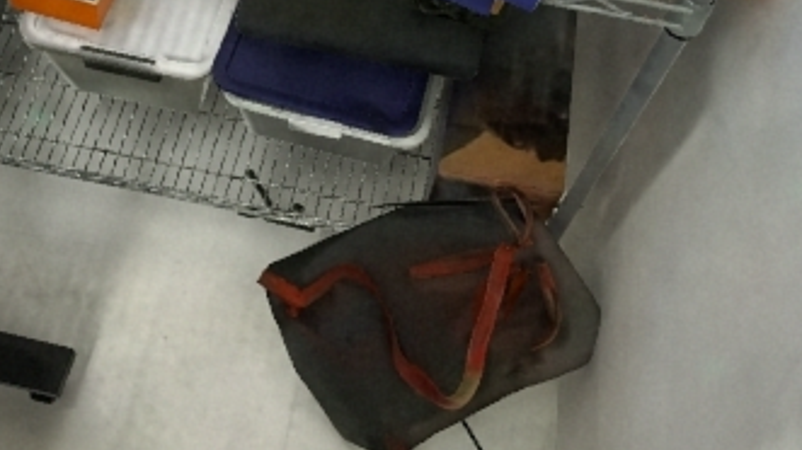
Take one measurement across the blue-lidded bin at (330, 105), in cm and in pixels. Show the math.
Real size ≈ 31.5 cm
Edges: (216, 58), (428, 134)
Size in the image = √((428 - 216)² + (134 - 58)²) = 225 px
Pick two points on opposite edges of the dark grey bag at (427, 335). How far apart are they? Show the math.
Real size ≈ 41.2 cm
Edges: (312, 396), (570, 261)
Size in the image = √((570 - 312)² + (396 - 261)²) = 291 px
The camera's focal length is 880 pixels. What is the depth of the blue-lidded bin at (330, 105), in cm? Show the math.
Distance = focal length × real size / size in the image = 880 × 31.5 / 225 = 123.2 cm
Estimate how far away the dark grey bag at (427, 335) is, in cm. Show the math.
Distance = focal length × real size / size in the image = 880 × 41.2 / 291 = 124.6 cm
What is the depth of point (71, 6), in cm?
122.1
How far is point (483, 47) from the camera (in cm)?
131.0
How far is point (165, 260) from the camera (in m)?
1.437
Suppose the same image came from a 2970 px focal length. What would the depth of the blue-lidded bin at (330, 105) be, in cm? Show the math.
Distance = focal length × real size / size in the image = 2970 × 31.5 / 225 = 415.8 cm
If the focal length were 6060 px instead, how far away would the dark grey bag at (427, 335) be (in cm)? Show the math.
Distance = focal length × real size / size in the image = 6060 × 41.2 / 291 = 858.0 cm
